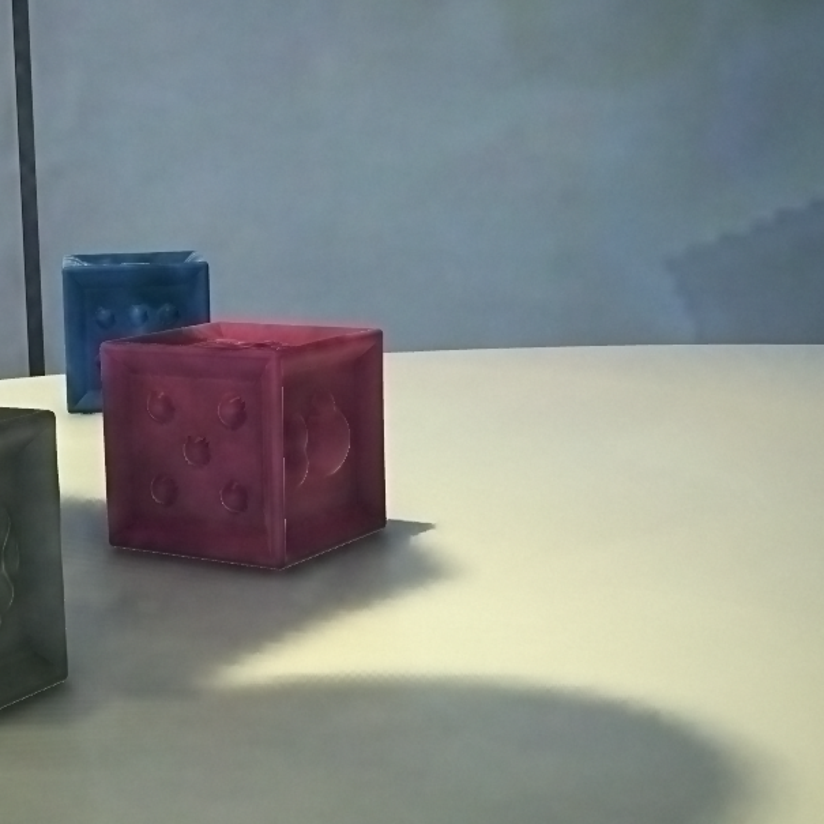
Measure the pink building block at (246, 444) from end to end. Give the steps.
Real span: about 7.3 cm
Edge pixels: (104, 448), (384, 442)
Span in the image = sqrt((384 - 104)^2 + (448 - 442)^2) = 280 px
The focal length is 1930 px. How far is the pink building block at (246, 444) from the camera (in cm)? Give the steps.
Depth = focal length * real span / span in the image = 1930 * 7.3 / 280 = 50.3 cm
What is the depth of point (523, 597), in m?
0.44
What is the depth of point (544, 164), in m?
1.31
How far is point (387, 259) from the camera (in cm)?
135.0
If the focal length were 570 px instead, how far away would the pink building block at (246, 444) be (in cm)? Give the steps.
Depth = focal length * real span / span in the image = 570 * 7.3 / 280 = 14.9 cm
